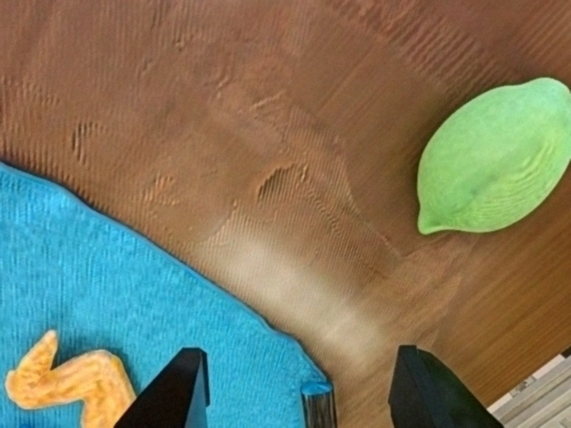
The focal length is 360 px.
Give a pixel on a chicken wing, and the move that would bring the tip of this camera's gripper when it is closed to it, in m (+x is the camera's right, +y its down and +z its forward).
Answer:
[95,380], offset (-0.094, 0.032, 0.062)

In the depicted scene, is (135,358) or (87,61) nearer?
(87,61)

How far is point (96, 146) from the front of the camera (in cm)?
15.1

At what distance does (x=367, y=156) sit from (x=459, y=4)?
6.5 centimetres

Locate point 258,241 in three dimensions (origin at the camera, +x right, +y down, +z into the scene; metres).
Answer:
(-0.013, 0.013, 0.165)

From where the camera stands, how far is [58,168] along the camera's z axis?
15.4 centimetres

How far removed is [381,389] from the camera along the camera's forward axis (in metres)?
0.194

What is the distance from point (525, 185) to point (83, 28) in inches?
6.54

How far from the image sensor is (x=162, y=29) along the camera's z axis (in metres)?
0.136

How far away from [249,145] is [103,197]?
0.069m

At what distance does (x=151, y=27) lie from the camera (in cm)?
13.6

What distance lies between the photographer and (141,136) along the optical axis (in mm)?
149

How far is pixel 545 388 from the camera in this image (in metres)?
0.270

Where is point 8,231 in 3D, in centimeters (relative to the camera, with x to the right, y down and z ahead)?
(-12.5, 0.8, 16.1)

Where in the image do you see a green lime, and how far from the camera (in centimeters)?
(515,171), 11.0 centimeters

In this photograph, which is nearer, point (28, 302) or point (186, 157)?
point (186, 157)

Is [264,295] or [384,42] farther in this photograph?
[264,295]

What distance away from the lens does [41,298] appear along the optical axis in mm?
172

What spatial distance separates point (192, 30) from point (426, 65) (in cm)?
9.2
